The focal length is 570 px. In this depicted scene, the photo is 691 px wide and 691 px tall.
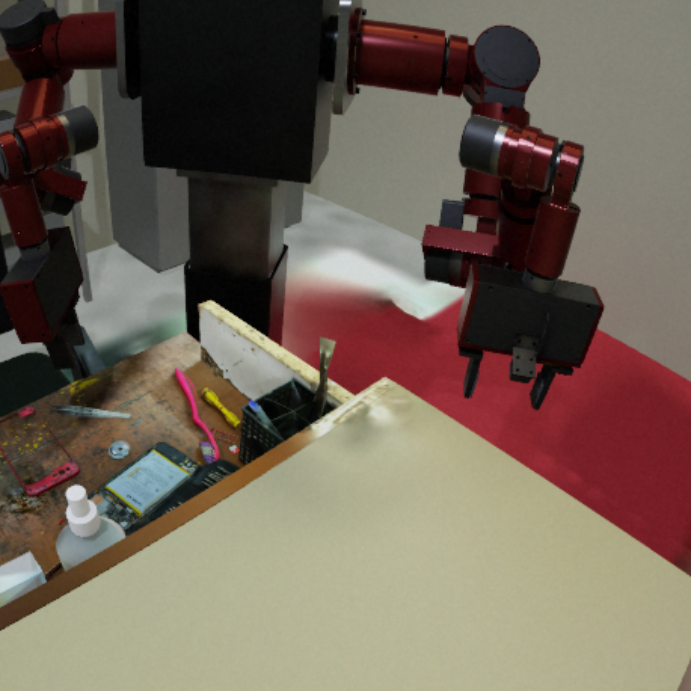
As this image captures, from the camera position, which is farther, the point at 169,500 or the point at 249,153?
the point at 249,153

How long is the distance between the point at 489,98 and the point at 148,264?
7.004 ft

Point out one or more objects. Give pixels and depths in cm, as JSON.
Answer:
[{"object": "opened black phone", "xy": [130, 491], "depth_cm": 62.6}]

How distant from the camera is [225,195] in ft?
2.97

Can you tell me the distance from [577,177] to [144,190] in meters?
2.15

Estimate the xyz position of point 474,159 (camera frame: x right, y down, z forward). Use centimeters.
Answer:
(13.1, -18.2, 53.9)

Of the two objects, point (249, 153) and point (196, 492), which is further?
point (249, 153)

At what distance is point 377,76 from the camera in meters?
0.80

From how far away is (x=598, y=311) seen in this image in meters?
0.58

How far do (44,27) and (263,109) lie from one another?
0.44 meters

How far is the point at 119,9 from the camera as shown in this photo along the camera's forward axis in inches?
28.30

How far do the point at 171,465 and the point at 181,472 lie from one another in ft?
0.06

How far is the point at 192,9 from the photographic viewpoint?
0.72 m

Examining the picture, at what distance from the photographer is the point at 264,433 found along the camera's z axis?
638 millimetres

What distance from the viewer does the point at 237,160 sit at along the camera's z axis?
2.796ft

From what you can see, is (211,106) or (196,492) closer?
(196,492)

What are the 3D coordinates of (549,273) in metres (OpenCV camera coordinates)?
(0.213, -0.073, 0.565)

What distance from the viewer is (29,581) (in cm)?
38.3
